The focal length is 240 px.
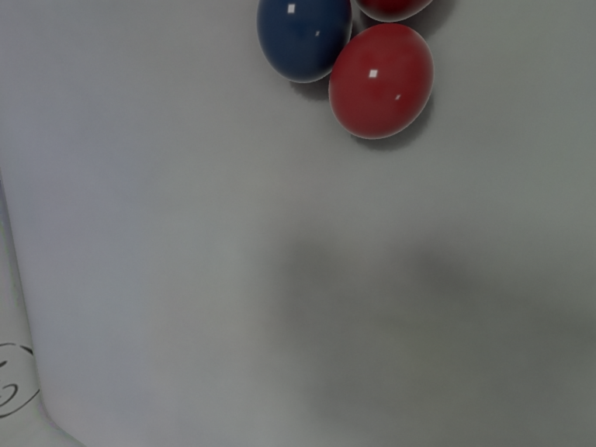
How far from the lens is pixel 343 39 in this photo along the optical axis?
83mm

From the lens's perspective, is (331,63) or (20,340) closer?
(331,63)

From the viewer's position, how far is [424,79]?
0.073 m

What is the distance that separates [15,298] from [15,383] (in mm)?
106

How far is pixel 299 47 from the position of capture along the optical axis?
80 mm

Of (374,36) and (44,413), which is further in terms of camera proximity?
(44,413)

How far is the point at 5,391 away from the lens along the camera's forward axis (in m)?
0.254

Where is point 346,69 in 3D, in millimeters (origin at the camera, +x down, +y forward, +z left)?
(-49, 75, -15)

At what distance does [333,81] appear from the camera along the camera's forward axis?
0.082 metres

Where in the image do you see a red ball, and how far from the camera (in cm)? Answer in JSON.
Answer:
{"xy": [373, 71], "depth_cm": 7.1}

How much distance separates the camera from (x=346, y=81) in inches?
3.00

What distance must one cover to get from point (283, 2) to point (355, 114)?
0.041m

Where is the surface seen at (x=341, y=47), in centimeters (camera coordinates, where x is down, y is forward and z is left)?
(-6.3, 8.6, -1.6)

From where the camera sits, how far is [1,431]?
257 mm

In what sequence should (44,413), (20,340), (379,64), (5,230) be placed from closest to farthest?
(379,64)
(5,230)
(20,340)
(44,413)

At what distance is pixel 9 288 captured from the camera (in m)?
0.232

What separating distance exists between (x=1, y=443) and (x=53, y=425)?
41 millimetres
